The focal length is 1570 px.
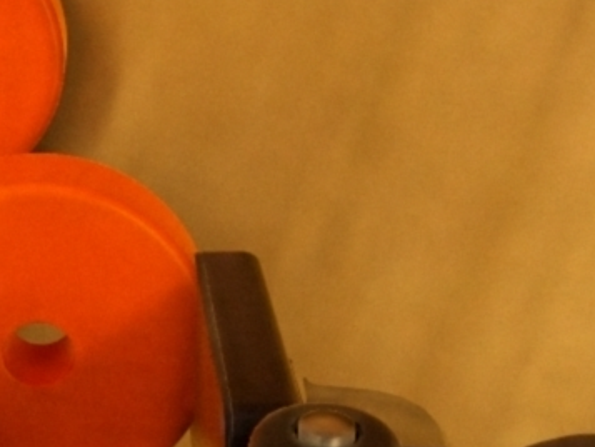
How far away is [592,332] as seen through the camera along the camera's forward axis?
221 mm

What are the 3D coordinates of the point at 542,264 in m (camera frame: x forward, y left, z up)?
(0.216, -0.032, -0.005)

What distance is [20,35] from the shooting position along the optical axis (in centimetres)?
18.6

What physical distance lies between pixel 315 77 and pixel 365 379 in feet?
0.14

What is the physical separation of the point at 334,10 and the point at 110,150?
0.03 m

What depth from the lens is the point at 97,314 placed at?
159 millimetres

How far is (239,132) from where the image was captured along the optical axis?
0.20 m

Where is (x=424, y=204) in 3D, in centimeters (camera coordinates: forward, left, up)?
(21.1, -1.7, 0.3)

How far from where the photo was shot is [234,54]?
201 millimetres

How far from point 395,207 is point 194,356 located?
0.184ft

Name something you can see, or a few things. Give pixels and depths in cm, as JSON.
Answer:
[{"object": "orange ring", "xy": [10, 392], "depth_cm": 16.2}]

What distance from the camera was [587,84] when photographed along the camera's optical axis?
0.21 meters

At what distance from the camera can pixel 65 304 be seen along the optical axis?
0.520 ft

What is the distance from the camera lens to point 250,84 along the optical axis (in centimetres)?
20.2
